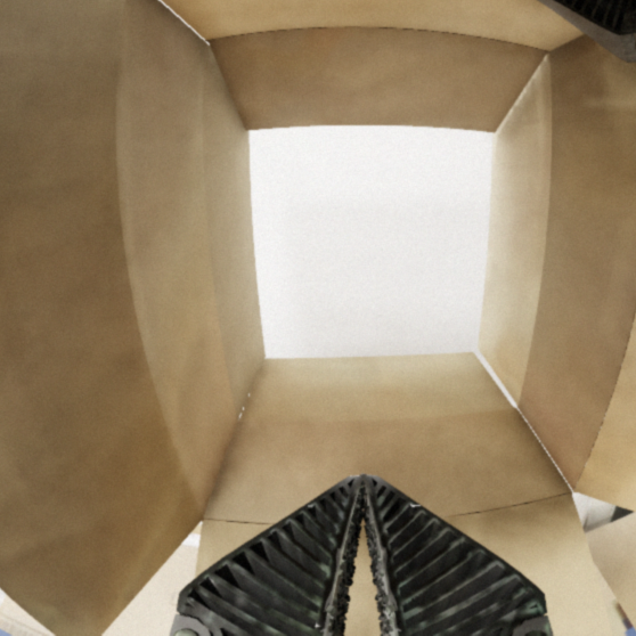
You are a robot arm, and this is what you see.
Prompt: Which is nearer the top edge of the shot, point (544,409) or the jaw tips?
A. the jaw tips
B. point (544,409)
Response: B

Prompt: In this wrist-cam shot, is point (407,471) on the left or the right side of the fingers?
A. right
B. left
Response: A

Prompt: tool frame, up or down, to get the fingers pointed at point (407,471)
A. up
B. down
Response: B

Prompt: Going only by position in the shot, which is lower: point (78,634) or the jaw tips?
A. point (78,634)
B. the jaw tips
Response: A

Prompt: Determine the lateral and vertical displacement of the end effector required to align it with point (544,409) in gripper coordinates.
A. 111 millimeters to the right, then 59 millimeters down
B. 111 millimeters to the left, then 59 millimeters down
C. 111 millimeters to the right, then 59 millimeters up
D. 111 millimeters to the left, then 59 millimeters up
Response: A

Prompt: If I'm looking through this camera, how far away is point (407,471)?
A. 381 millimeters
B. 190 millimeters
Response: B

